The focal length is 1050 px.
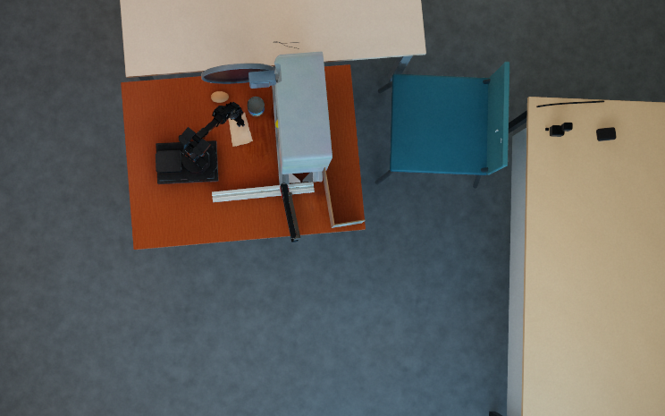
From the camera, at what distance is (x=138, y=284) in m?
4.82

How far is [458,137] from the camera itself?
449.2 centimetres

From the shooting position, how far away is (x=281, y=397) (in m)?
4.82

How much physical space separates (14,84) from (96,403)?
1509 mm

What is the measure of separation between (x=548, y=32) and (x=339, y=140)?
1.43 meters

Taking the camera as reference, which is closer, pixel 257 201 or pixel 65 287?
pixel 257 201

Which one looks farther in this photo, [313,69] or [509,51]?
[509,51]

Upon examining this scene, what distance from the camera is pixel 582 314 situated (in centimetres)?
417.6

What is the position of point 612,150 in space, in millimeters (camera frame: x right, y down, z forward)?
(1125, -230, 4231)

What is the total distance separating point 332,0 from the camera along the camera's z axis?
422.4cm

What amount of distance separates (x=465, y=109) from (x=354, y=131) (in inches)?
23.31

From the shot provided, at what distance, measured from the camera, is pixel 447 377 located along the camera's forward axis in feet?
15.98

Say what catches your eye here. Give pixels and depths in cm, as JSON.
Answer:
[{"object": "washing machine door", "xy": [250, 74], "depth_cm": 389.8}]

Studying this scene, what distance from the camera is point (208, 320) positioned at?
15.840 feet

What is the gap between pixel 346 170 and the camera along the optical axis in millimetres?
4165

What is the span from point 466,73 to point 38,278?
7.211 ft

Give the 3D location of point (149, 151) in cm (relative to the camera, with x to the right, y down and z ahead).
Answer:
(-71.7, -22.1, 412.7)

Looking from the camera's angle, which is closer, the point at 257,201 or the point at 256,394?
the point at 257,201
